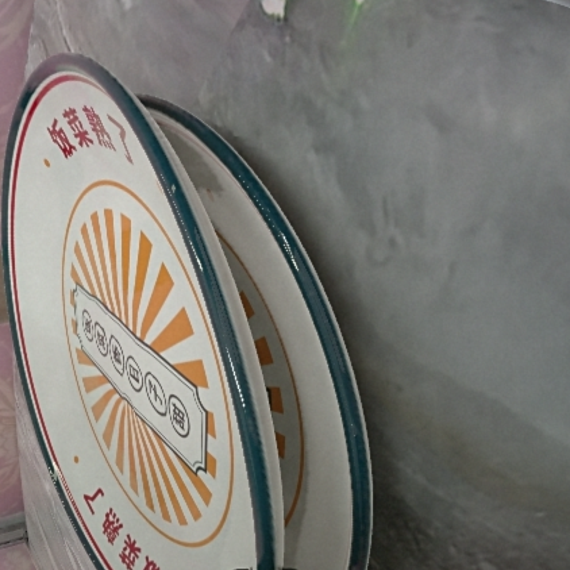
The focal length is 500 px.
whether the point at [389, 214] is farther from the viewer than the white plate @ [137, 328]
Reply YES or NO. NO
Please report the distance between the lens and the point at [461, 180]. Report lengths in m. 0.089 meters
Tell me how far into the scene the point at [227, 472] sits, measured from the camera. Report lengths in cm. 11.8 centimeters
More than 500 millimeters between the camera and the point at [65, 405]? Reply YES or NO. NO
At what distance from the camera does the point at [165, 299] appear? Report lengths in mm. 127 millimeters
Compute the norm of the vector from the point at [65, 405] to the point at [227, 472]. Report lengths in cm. 12.9 centimeters
